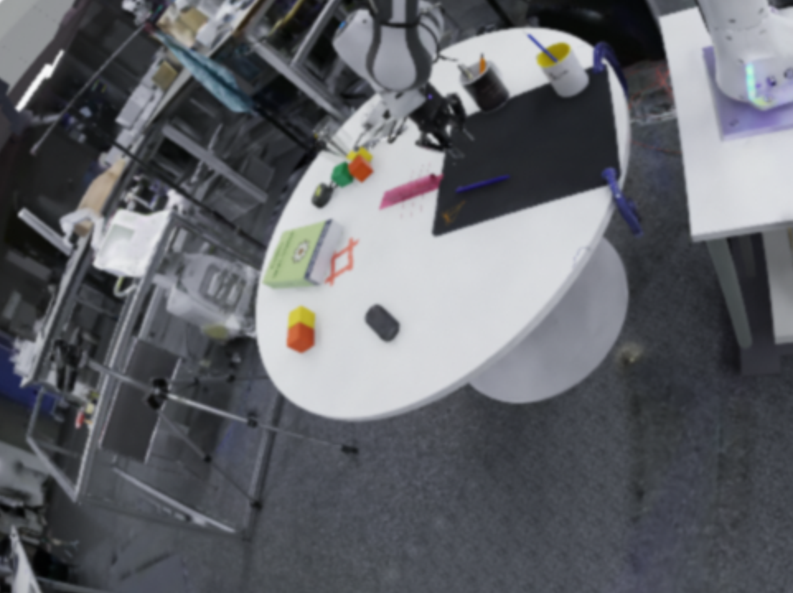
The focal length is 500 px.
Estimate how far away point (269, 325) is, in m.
1.35
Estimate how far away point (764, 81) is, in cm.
65.0
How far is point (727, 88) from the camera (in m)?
0.71
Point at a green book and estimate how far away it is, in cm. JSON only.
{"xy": [307, 252], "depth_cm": 129.6}
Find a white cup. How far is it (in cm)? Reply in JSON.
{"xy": [567, 81], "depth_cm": 98.2}
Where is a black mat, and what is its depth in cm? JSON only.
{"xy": [551, 168], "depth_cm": 95.9}
